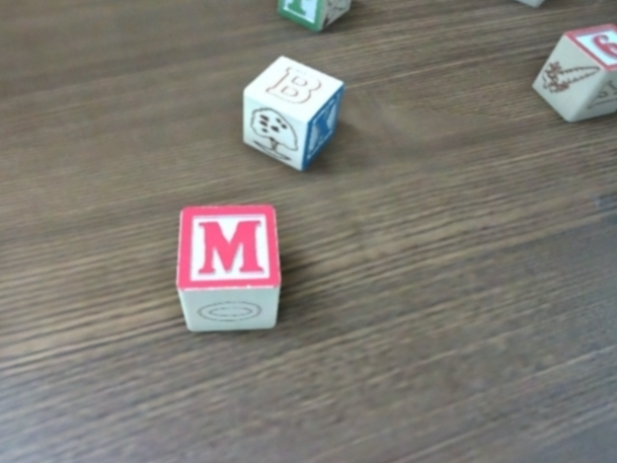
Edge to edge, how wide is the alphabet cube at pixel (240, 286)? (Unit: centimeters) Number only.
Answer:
3.0
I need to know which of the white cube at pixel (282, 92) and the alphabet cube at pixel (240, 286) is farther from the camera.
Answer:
white cube
